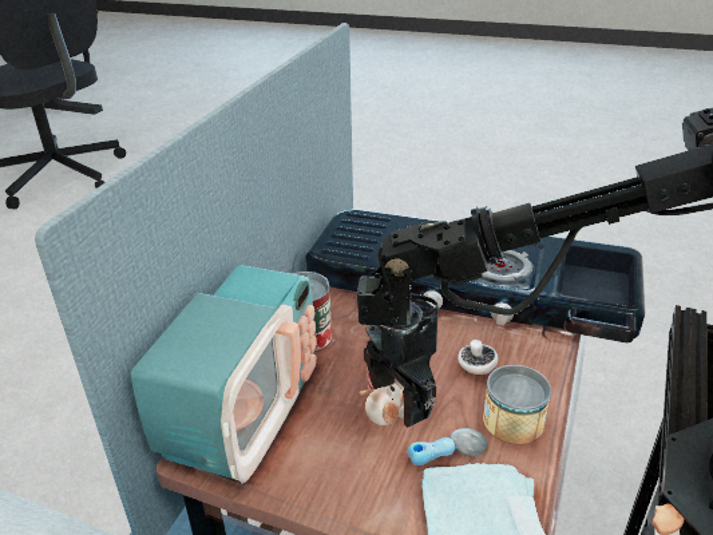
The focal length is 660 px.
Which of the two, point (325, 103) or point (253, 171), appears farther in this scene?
point (325, 103)

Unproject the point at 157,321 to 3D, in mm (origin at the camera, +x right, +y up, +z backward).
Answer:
(-204, -56, -670)

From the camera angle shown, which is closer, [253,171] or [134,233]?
[134,233]

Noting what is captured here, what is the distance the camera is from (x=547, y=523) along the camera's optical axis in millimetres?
643

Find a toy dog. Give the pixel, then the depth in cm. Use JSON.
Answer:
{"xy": [384, 412], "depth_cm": 63.1}

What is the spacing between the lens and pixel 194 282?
726 millimetres

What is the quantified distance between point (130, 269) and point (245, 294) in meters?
0.152

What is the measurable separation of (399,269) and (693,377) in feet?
1.628

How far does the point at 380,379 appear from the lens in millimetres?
666

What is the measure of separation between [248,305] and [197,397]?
129 millimetres

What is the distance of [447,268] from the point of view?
525 millimetres

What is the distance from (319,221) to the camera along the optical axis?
1.052 meters

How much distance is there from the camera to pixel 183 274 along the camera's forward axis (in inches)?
27.66

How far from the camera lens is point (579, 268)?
982 millimetres

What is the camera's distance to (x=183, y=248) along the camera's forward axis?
2.274 feet

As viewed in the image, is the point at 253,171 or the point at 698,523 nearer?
the point at 698,523

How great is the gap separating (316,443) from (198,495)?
0.443 ft

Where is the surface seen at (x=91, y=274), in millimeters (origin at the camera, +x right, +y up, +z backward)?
(-229, -6, -563)
